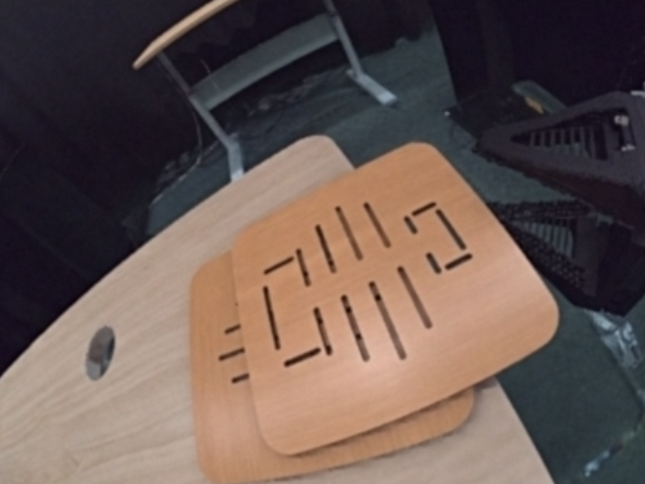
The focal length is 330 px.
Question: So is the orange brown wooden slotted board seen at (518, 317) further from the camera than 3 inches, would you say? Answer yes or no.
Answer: yes

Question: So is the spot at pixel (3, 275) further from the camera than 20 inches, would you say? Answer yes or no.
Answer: yes

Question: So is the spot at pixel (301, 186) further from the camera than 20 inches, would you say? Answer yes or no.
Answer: no

